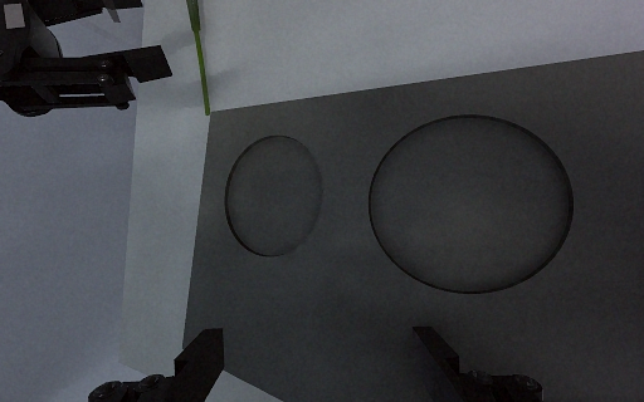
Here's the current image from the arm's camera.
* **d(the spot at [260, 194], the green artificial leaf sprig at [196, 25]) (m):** 0.23
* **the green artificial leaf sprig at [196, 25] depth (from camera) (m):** 0.28
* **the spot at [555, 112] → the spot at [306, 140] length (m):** 0.12
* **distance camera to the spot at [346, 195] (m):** 0.14
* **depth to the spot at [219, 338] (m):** 0.09
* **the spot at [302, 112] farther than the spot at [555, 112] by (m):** 0.06
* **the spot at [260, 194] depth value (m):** 0.17
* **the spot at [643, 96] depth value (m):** 0.09
